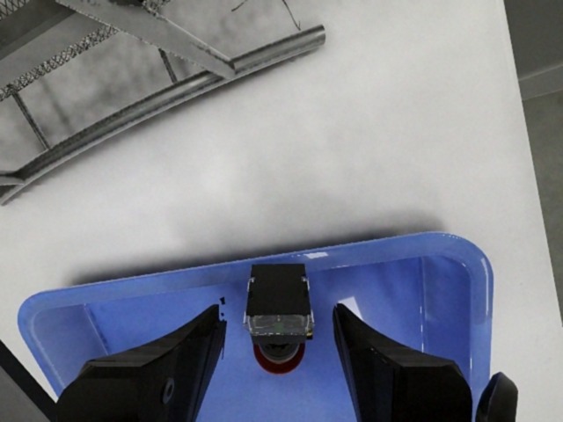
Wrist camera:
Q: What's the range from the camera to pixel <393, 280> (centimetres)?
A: 15.0 cm.
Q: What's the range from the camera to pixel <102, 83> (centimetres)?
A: 13.5 cm.
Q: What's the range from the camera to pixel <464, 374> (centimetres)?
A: 13.4 cm.
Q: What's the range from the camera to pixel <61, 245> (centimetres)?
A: 16.8 cm.
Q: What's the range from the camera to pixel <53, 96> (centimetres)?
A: 13.9 cm.
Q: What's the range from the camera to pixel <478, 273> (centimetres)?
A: 11.3 cm.
